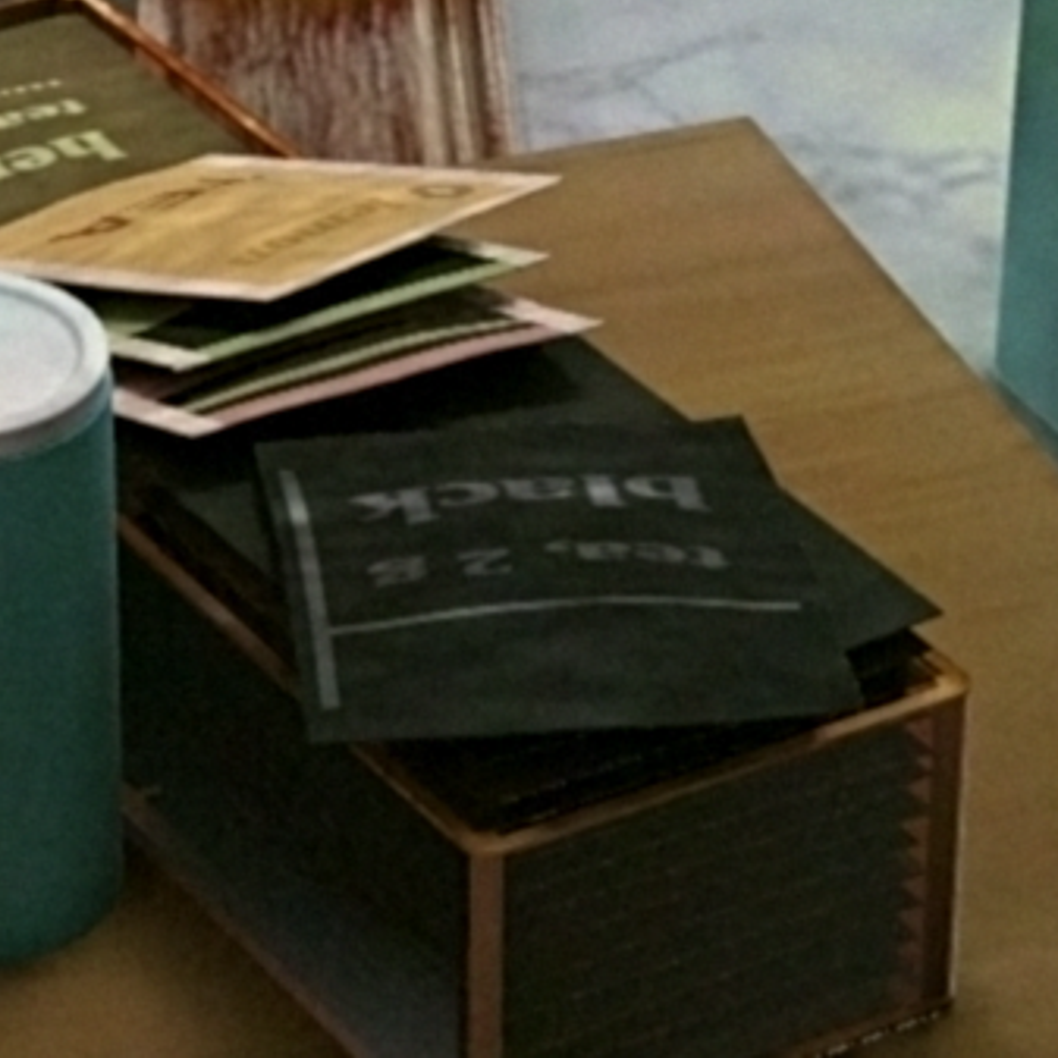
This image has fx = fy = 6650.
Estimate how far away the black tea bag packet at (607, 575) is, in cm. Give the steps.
Real size: about 6.9 cm
Opposite edges: (285, 592), (812, 565)
Size in the image = sqrt((812 - 285)^2 + (592 - 565)^2) = 528 px
Distance from the camera = focal length * real size / size in the image = 6650 * 6.9 / 528 = 86.9 cm
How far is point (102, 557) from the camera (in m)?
0.899
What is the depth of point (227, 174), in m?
0.992
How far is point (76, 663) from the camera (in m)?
0.900
